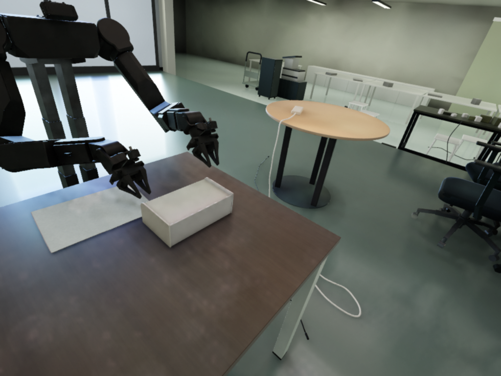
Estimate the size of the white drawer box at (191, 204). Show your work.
True size ≈ 26.1 cm
Edge pixels: (150, 228), (223, 187)
Apparent size = √((223 - 150)² + (228 - 187)²) = 84 px
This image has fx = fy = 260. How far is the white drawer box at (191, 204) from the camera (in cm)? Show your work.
Distance = focal length · true size / apparent size = 260 · 26.1 / 84 = 80.8 cm
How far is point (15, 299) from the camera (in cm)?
54.2
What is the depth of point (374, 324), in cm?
140.2
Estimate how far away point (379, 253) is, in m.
1.883
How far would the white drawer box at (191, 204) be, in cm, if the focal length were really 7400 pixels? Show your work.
Distance = focal length · true size / apparent size = 7400 · 26.1 / 84 = 2299.3 cm
